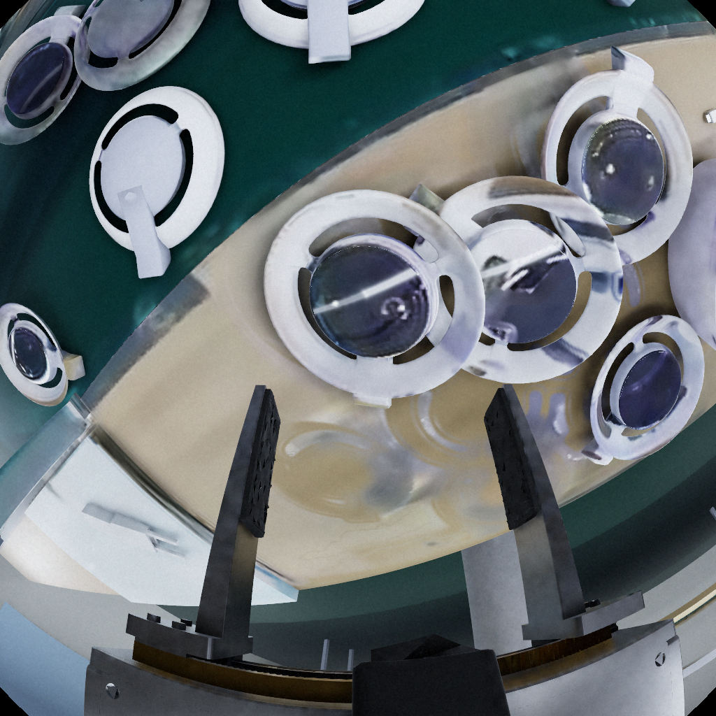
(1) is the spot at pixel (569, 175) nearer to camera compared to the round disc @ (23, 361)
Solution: yes
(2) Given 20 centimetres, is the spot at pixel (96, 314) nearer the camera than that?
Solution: no
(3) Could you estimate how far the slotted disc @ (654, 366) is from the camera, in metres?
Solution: 0.20 metres
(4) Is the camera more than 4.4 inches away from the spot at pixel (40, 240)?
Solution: yes
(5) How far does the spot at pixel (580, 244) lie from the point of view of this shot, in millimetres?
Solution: 181 millimetres
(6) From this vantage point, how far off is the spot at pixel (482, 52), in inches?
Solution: 6 inches
